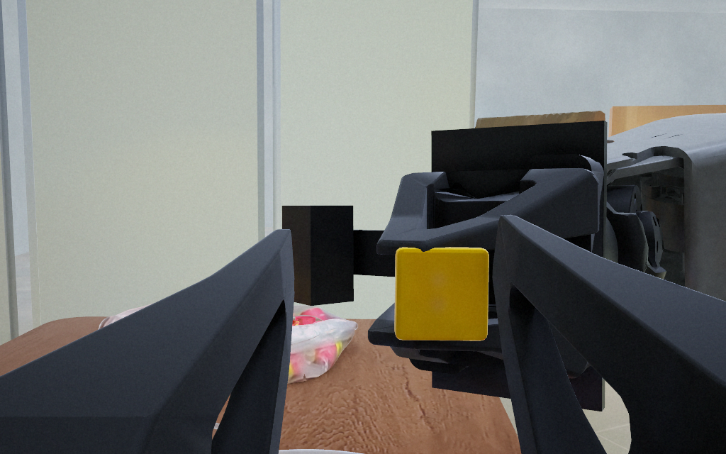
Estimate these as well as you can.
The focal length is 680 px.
The camera sees point 300,341 at a depth of 72.5 centimeters.
Point 427,345 is at a depth of 16.9 centimeters.
From the camera's viewpoint, the closer of point 259,328 and point 329,223 is point 259,328.
Point 540,453 and point 300,341 sit about 63.6 centimeters from each other.
The distance of point 427,345 from point 259,328 is about 8.2 centimeters.
Looking through the camera, point 274,297 is about 10.6 centimeters away.
The straight-line distance between point 274,297 and point 402,320 is 6.4 centimeters.
